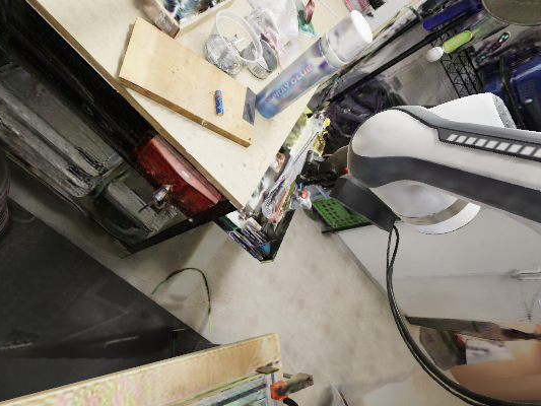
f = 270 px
**Question:** Measure how far the spot at (102,87) and the spot at (510,264) are from each other. Report lengths in inches.
**Answer:** About 88.7 inches, straight-line.

**Question:** What's the distance to the wooden board located at (172,69) from the camera position, in inches?
**Answer:** 18.5 inches from the camera.

**Question:** I want to know how far the spot at (330,68) is from the camera. Report lengths in inches.
**Answer:** The spot at (330,68) sits about 20.4 inches away.

**Question:** Not the pixel distance, the real one: how far is the spot at (418,61) from the clear plastic tub located at (217,50), in inches?
**Answer:** 59.4 inches

**Question:** Let me know the depth of the clear plastic tub located at (217,50). Report lengths in inches.
**Answer:** Roughly 21.2 inches from the viewpoint.

**Question:** Quick one: the spot at (510,264) or the spot at (164,61), which is farther out from the camera?
**Answer:** The spot at (510,264) is further.

**Question:** Any idea how far the spot at (330,68) is from the wooden board located at (172,69), in inches?
**Answer:** Around 11.4 inches, point to point.

